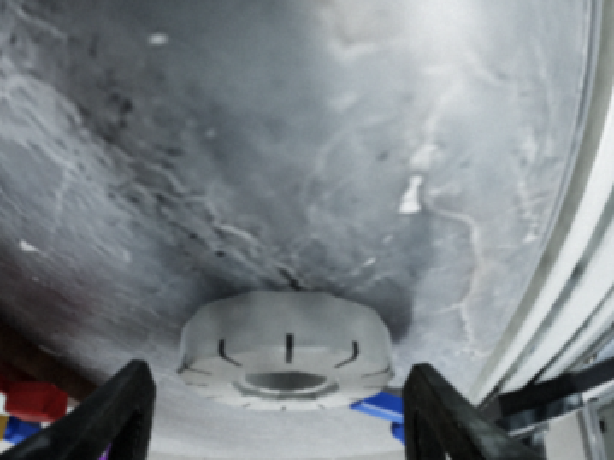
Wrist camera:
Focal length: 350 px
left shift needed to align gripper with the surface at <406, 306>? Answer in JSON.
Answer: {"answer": false}
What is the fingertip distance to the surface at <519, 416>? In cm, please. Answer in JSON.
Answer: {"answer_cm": 18.9}
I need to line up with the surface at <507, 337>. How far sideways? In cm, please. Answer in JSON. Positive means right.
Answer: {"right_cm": 9.7}
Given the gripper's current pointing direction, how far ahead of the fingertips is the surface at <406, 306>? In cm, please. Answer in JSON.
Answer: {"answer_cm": 0.7}
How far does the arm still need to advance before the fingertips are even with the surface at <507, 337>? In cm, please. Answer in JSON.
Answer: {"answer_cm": 2.5}
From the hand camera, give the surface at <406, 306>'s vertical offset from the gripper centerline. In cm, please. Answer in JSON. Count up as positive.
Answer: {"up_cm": 2.4}
